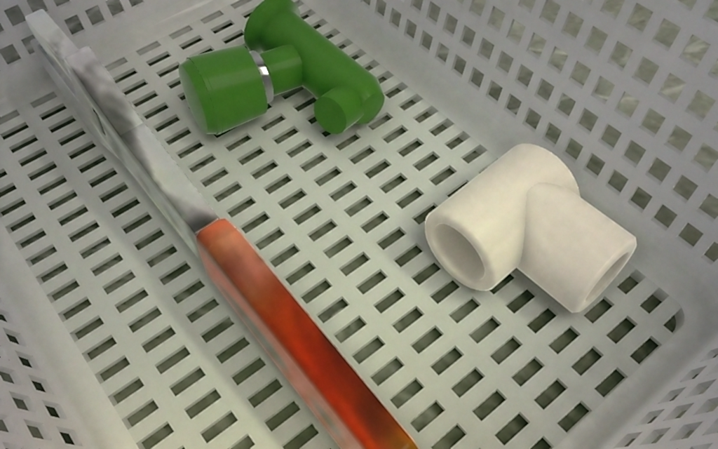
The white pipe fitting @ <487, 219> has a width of 0.06 m.
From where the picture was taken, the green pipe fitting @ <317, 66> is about 0.28 m away.
